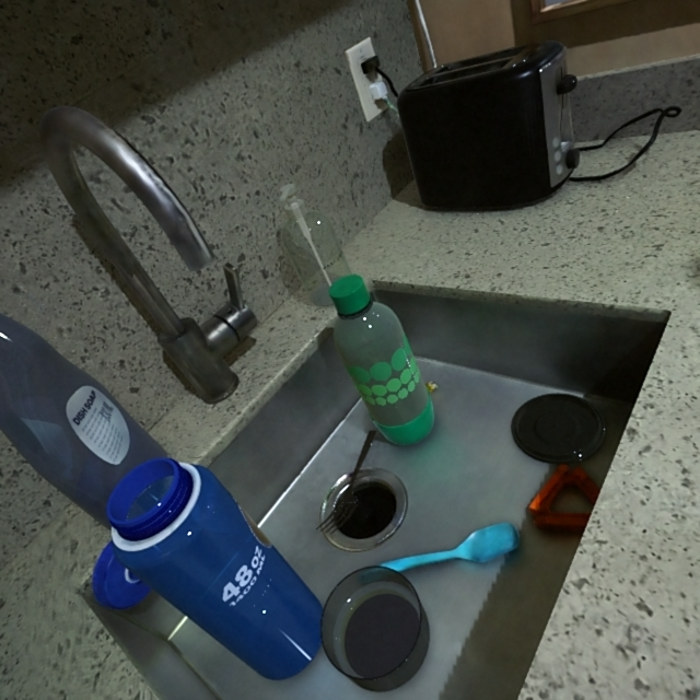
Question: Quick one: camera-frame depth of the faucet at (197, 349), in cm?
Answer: 58.6

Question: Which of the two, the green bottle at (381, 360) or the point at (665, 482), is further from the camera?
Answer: green bottle at (381, 360)

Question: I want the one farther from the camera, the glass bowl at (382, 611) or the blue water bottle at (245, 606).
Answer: glass bowl

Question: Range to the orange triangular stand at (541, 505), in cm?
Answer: 52.0

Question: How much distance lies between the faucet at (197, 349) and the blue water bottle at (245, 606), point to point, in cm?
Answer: 30.0

